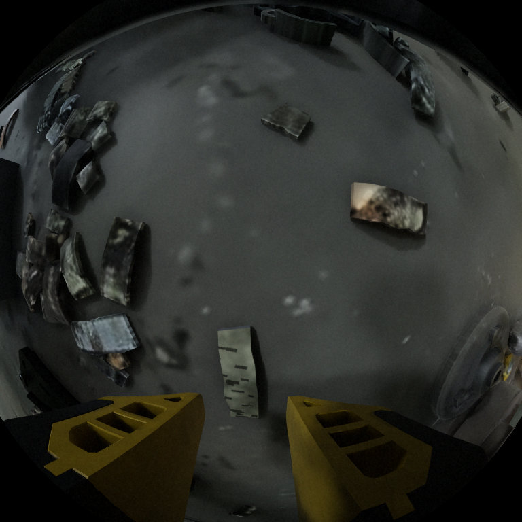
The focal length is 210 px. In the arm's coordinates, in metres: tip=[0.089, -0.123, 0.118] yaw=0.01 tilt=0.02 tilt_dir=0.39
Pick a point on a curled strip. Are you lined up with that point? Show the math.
Curled strip: at (240, 398)
Going straight down, the gripper lands at: (247, 375)
Gap right in the picture ≈ -0.004 m
Gap up in the picture ≈ -0.016 m
Picture right, in the arm's axes = (cos(yaw), sin(yaw)) = (cos(0.01), sin(0.01)) = (1.000, 0.010)
Picture up, in the arm's axes = (-sin(yaw), cos(yaw)) = (-0.010, 1.000)
Move = gap right × picture right + gap up × picture up = -0.004 × (1.000, 0.010) + (-0.016) × (-0.010, 1.000) = (-0.004, -0.016) m
New position = tip + move = (0.089, -0.123) + (-0.004, -0.016) = (0.085, -0.139) m
Length of the move = √((-0.004)² + (-0.016)²) = 0.016 m
Lined up (within 0.02 m)? 0.016 < 0.02, so yes
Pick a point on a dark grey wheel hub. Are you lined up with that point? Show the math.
Dark grey wheel hub: at (485, 336)
Going straight down, the gripper lands at: (247, 375)
Gap right in the picture ≈ 0.187 m
Gap up in the picture ≈ -0.003 m
Picture right, in the arm's axes = (cos(yaw), sin(yaw)) = (cos(0.01), sin(0.01)) = (1.000, 0.010)
Picture up, in the arm's axes = (-sin(yaw), cos(yaw)) = (-0.010, 1.000)
Move = gap right × picture right + gap up × picture up = 0.187 × (1.000, 0.010) + (-0.003) × (-0.010, 1.000) = (0.187, -0.001) m
New position = tip + move = (0.089, -0.123) + (0.187, -0.001) = (0.276, -0.124) m
Length of the move = √(0.187² + (-0.001)²) = 0.187 m
Lined up (within 0.02 m)? 0.187 ≥ 0.02, so no
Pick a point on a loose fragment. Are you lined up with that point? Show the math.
Loose fragment: at (281, 115)
Going straight down, the gripper lands at: (247, 375)
Gap right in the picture ≈ 0.017 m
Gap up in the picture ≈ 0.131 m
Picture right, in the arm's axes = (cos(yaw), sin(yaw)) = (cos(0.01), sin(0.01)) = (1.000, 0.010)
Picture up, in the arm's axes = (-sin(yaw), cos(yaw)) = (-0.010, 1.000)
Move = gap right × picture right + gap up × picture up = 0.017 × (1.000, 0.010) + 0.131 × (-0.010, 1.000) = (0.016, 0.131) m
New position = tip + move = (0.089, -0.123) + (0.016, 0.131) = (0.105, 0.008) m
Length of the move = √(0.016² + 0.131²) = 0.132 m
Lined up (within 0.02 m)? 0.132 ≥ 0.02, so no
